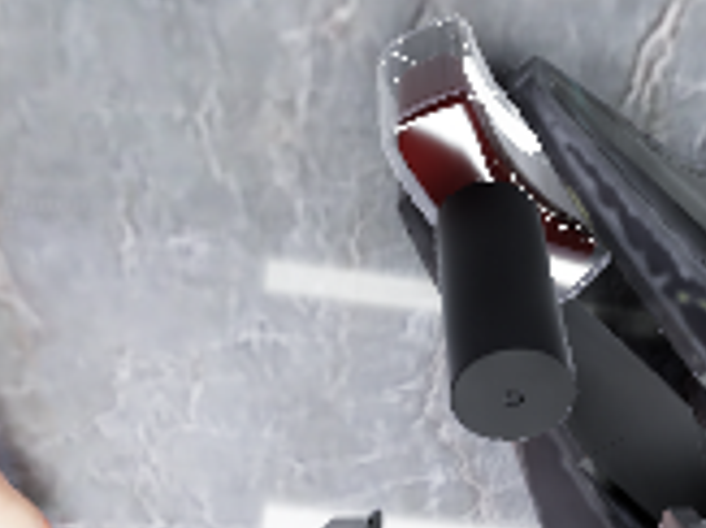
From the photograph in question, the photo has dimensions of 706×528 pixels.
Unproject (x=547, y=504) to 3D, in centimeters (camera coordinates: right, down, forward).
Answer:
(2.8, 3.4, 15.8)

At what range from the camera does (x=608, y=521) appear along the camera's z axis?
153 millimetres

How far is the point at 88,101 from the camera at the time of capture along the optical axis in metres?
0.182

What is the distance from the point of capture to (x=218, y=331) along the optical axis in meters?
0.210

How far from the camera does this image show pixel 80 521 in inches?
9.59

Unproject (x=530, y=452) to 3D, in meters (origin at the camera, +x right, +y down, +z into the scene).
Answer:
(0.026, 0.027, 0.160)

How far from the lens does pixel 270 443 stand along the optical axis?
8.95 inches

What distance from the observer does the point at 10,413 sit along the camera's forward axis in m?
0.224

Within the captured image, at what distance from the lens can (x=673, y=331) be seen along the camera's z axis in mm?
148

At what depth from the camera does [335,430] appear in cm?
22.4

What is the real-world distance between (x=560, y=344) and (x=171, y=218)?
8.6 cm
